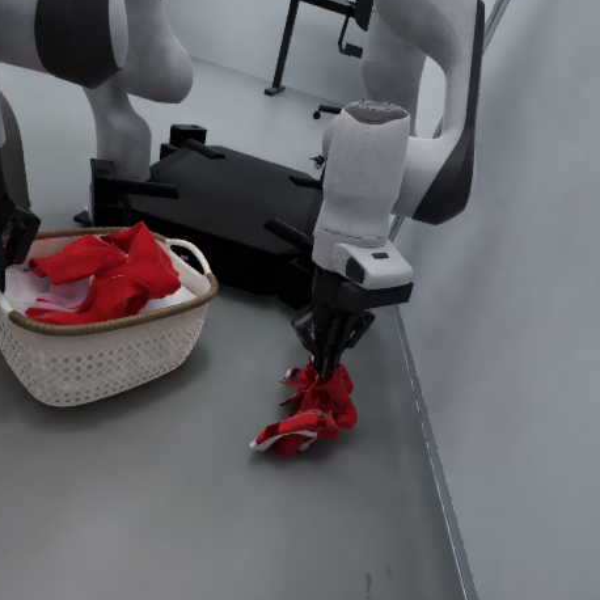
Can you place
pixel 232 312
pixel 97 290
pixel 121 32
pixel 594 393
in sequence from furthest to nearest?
1. pixel 232 312
2. pixel 97 290
3. pixel 121 32
4. pixel 594 393

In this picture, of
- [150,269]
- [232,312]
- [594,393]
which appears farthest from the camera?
[232,312]

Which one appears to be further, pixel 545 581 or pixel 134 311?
pixel 134 311

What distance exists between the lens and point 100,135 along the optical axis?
85.6 cm

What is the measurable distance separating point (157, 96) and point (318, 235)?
0.531 metres

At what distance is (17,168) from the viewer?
65.9 cm

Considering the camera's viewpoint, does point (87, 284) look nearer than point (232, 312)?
Yes

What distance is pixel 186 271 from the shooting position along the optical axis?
0.671m

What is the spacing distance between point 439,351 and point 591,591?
36.9 cm

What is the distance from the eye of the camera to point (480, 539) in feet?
1.374

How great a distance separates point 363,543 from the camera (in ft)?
1.635

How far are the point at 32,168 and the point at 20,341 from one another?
88.8cm

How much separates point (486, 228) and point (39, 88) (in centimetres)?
199.1

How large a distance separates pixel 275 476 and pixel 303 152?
1.901 m

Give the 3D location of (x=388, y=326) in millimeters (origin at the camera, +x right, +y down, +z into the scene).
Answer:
(198, 66, 966)

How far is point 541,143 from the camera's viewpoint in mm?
567

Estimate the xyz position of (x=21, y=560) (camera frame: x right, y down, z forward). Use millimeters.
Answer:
(-277, 258, 372)

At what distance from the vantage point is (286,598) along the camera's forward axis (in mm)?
418

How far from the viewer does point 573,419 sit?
36.6cm

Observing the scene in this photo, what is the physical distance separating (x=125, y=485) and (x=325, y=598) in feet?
0.864

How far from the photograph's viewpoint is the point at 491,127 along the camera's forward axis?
2.389 feet

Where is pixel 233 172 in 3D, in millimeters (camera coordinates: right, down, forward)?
(-185, -340, 1156)

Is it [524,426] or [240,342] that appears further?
[240,342]
